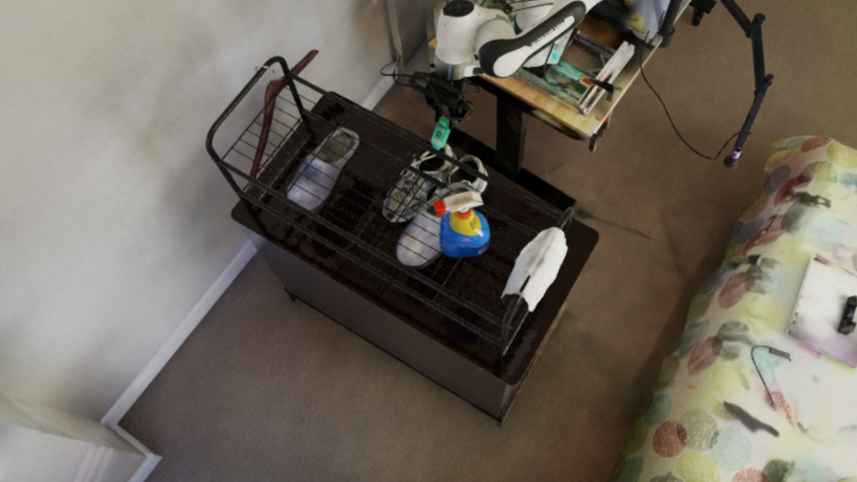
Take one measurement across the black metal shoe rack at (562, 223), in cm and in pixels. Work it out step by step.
Actual size ≈ 34.6 cm
Edges: (347, 258), (415, 138)
Size in the image = √((415 − 347)² + (258 − 138)²) = 138 px
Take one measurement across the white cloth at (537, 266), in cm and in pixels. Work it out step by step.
Actual size ≈ 9.2 cm
Edges: (517, 257), (556, 275)
Size in the image = √((556 − 517)² + (275 − 257)²) = 43 px
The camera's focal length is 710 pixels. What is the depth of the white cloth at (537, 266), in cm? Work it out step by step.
Depth = focal length × actual size ÷ size in the image = 710 × 9.2 ÷ 43 = 151.9 cm
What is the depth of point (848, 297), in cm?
215.8
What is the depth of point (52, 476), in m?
1.963
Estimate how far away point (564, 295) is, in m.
1.877
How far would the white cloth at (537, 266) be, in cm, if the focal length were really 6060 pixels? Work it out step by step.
Depth = focal length × actual size ÷ size in the image = 6060 × 9.2 ÷ 43 = 1296.6 cm
